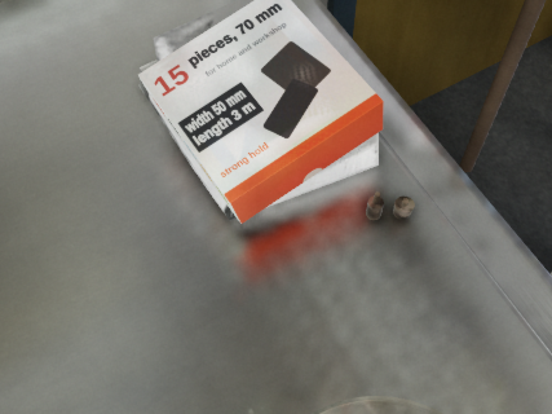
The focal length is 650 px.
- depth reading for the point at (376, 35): 146.8 cm
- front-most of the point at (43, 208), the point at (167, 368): the point at (167, 368)
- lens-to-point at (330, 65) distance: 57.3 cm
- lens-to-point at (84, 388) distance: 53.2 cm
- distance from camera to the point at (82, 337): 55.5 cm
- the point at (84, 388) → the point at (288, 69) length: 32.6 cm
